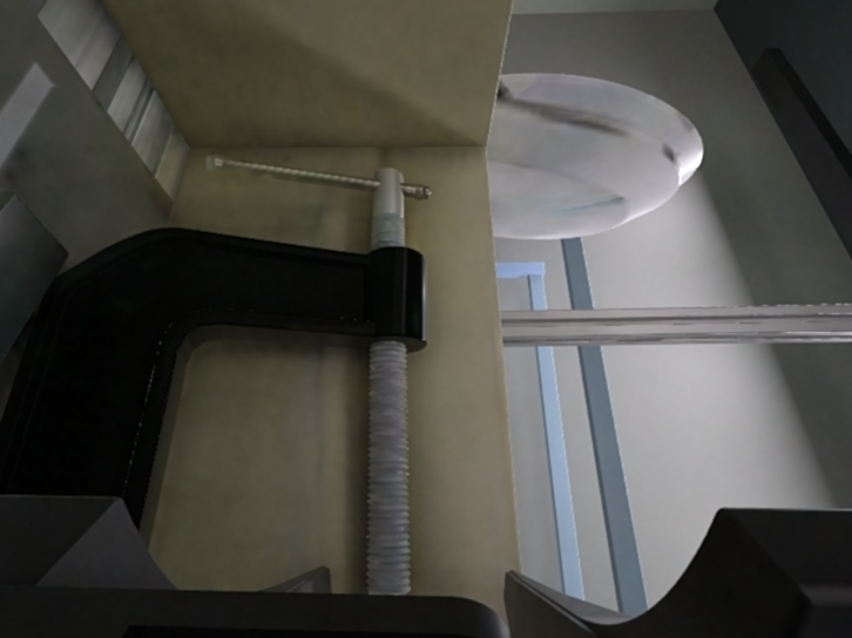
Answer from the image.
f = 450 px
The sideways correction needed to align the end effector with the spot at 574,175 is 149 mm to the right.
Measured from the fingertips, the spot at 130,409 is 108 mm away.
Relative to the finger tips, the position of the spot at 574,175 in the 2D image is higher.
